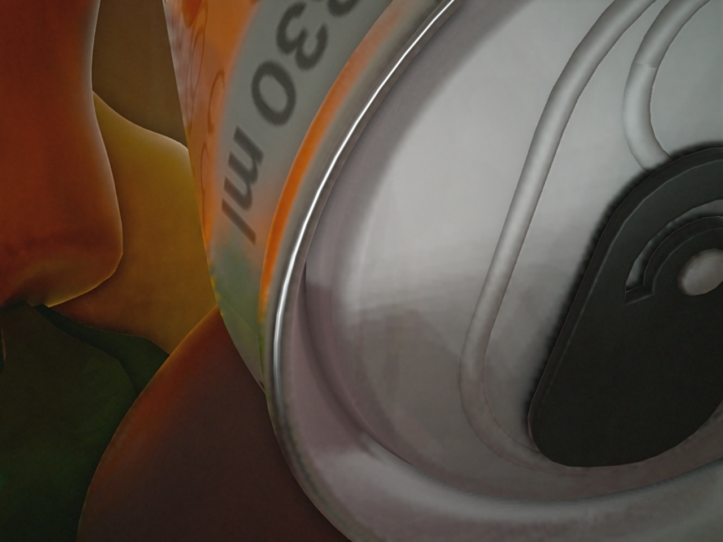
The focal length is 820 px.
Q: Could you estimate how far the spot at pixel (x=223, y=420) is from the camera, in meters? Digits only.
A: 0.080
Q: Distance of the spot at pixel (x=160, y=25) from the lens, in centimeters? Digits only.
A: 18.2
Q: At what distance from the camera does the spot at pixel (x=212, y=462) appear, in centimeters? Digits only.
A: 7.8
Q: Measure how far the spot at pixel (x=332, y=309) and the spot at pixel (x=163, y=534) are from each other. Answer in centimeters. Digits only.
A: 4.4
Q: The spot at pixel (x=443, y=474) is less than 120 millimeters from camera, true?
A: yes
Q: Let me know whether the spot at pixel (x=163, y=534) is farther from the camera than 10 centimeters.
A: no
